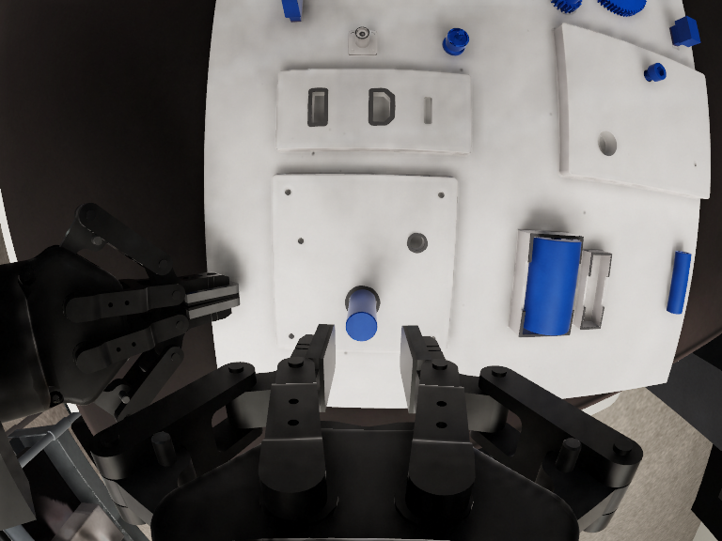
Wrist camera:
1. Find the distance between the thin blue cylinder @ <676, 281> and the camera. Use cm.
21.6
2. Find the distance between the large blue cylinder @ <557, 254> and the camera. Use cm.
19.2
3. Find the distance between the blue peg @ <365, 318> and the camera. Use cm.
18.4
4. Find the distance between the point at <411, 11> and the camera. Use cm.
19.3
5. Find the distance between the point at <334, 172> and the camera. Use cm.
21.7
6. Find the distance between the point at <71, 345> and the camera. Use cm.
14.0
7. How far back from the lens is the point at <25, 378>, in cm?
10.3
